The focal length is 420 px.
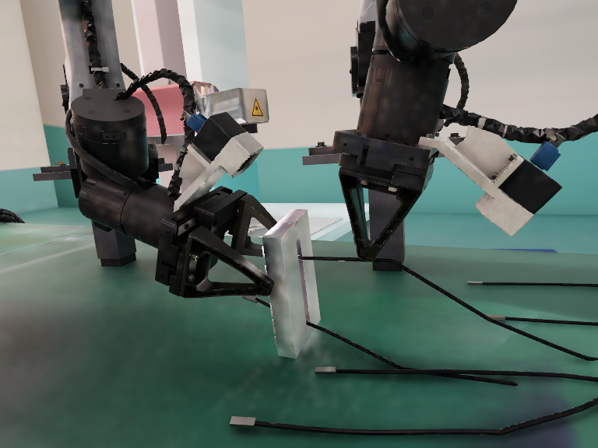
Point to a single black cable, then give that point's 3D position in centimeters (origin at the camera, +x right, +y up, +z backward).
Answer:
(332, 371), at (2.6, -11.7, -33.0)

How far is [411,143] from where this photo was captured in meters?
0.28

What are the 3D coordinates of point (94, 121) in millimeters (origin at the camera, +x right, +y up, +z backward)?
(-160, 80, -327)

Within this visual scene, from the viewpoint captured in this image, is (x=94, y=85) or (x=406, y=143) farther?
(x=94, y=85)

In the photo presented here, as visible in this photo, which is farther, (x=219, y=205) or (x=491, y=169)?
(x=219, y=205)

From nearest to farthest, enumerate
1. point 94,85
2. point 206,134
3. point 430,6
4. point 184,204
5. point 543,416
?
point 430,6, point 543,416, point 206,134, point 184,204, point 94,85

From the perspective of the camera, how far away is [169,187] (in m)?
0.38

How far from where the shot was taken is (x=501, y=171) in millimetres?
281

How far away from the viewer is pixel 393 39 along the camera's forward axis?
24.8cm

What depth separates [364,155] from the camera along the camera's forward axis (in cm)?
31.9

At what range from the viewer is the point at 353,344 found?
357 millimetres

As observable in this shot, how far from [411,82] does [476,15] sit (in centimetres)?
7.7

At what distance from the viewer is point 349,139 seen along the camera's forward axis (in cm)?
27.6

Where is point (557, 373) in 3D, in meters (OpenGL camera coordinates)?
(0.189, -0.110, -0.305)

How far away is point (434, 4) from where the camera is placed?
19.9 centimetres

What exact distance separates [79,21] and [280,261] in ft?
0.97

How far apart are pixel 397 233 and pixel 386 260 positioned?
233mm

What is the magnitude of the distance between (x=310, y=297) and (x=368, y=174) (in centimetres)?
14.3

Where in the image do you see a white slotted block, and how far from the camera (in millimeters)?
(294, 290), 354 millimeters
